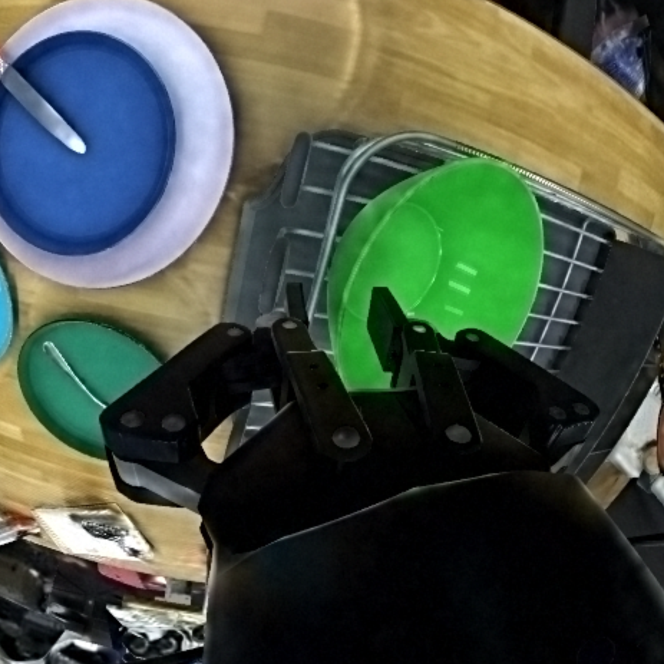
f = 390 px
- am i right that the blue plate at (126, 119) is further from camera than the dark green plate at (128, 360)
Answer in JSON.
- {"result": false}
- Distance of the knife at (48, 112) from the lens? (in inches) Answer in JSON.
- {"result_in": 8.1}
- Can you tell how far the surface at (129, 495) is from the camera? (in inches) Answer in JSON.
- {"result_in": 3.3}
